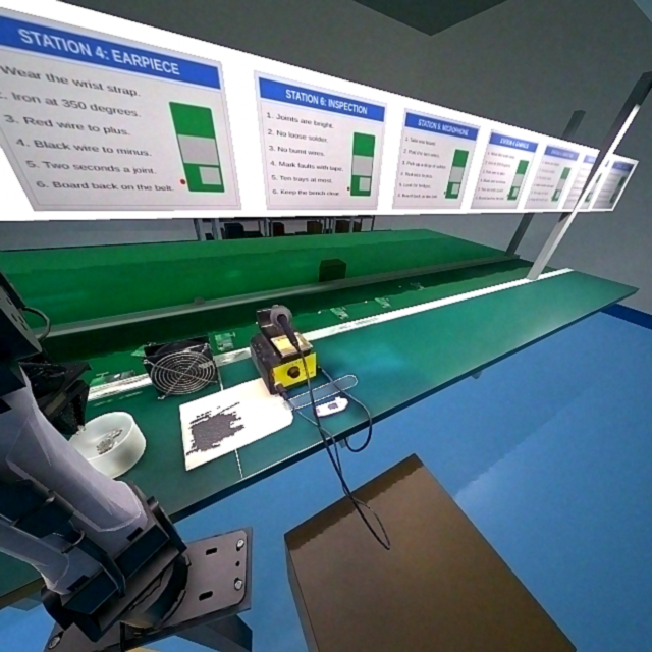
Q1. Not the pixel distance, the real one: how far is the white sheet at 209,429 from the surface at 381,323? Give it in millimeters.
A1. roughly 620 millimeters

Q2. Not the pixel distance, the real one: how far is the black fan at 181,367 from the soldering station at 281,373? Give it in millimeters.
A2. roughly 215 millimeters

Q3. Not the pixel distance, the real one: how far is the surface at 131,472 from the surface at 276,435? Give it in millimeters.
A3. roughly 245 millimeters

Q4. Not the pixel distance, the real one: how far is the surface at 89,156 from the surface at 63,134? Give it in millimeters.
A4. roughly 30 millimeters

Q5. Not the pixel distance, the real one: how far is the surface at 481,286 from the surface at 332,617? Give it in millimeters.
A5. roughly 1411 millimeters

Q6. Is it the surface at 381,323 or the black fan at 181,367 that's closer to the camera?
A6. the black fan at 181,367

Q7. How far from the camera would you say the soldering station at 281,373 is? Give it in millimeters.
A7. roughly 530 millimeters

